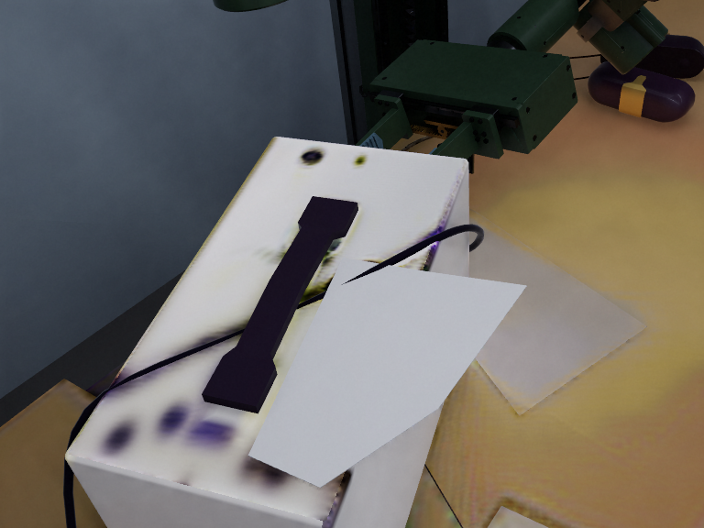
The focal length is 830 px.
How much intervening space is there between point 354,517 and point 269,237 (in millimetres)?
175

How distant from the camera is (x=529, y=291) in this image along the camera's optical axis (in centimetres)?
65.8

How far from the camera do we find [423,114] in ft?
2.255

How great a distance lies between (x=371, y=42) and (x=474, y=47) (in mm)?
423

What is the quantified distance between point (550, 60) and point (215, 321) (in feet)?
1.145

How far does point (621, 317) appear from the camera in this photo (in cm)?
63.0

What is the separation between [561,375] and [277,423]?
27.5cm

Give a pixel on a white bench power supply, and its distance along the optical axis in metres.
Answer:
(180,443), 0.392 metres

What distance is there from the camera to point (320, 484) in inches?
14.43

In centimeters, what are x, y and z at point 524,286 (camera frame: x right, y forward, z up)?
(9.1, 44.0, -1.2)

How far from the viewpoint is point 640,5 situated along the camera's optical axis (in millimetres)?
664

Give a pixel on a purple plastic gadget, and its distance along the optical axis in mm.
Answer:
(649, 87), 789 mm

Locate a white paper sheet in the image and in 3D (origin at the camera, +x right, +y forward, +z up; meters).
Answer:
(380,355), at (0.014, 0.416, -0.045)

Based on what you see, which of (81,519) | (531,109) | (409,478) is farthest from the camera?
(531,109)

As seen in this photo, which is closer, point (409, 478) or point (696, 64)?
point (409, 478)

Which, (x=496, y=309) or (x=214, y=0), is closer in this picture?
(x=496, y=309)

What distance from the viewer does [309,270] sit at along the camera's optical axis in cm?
45.2

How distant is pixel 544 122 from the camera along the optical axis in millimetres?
636

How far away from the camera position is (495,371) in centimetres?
60.5

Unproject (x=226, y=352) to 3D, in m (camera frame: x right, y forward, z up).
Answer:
(-0.064, 0.430, -0.046)
